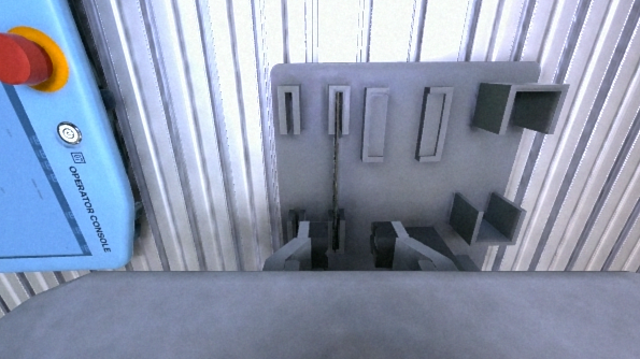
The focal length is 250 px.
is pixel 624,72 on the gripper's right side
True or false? True
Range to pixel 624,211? 25.2 centimeters
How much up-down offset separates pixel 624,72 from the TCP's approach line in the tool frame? 8.1 centimeters up
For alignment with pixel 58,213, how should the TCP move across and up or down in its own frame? 23.1 centimeters left, then 2.6 centimeters down
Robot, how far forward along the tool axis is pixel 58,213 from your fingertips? 6.5 centimeters
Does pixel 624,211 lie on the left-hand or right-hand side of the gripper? Right
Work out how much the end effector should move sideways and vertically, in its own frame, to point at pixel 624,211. 28.5 centimeters right, then 4.6 centimeters down
